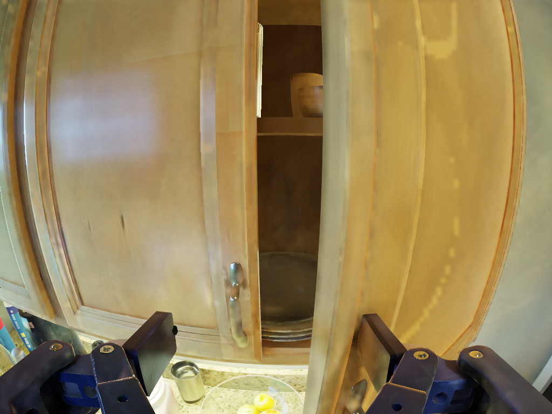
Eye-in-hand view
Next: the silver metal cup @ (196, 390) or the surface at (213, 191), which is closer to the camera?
The surface at (213, 191).
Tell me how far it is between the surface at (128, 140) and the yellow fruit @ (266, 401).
Approximately 75.5 cm.
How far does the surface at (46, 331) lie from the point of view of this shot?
Approximately 45.5 cm.
